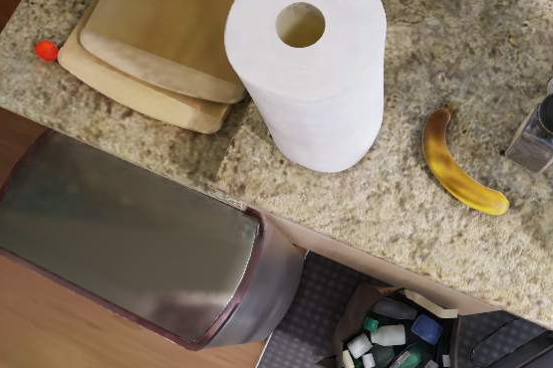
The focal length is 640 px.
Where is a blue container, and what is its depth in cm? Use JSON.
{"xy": [422, 328], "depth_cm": 142.1}
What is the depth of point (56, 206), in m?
1.179
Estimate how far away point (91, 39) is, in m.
1.014
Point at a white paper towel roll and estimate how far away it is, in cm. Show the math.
Position in the image: (333, 83)
Edge pixels: (229, 60), (383, 66)
Size in the image = √((383 − 229)² + (66 − 60)²) = 154 px
Physical size ≈ 15.1 cm
Distance = focal length × physical size / size in the image = 640 × 15.1 / 154 = 62.8 cm
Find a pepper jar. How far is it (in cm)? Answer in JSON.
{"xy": [540, 149], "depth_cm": 77.5}
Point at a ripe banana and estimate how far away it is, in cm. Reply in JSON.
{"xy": [473, 199], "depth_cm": 82.7}
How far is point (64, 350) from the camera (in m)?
1.731
